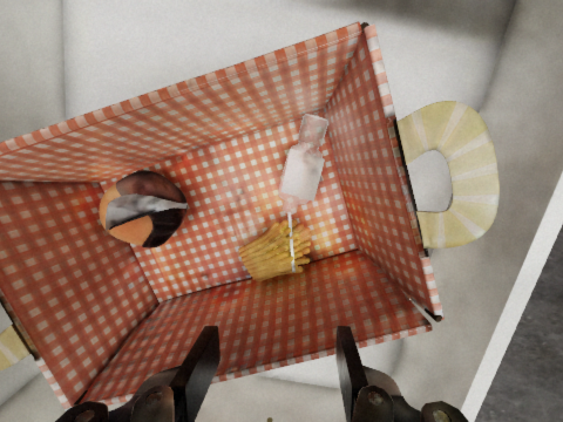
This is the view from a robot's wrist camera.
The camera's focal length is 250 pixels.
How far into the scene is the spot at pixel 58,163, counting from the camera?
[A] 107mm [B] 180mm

B

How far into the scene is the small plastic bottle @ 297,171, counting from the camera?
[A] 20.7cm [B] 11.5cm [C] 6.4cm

A

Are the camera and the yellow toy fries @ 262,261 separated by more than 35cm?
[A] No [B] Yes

A

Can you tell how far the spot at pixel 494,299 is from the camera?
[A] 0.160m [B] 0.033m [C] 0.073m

A

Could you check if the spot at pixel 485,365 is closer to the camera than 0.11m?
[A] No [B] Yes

A

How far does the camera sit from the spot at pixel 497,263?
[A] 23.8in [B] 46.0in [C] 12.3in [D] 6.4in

D

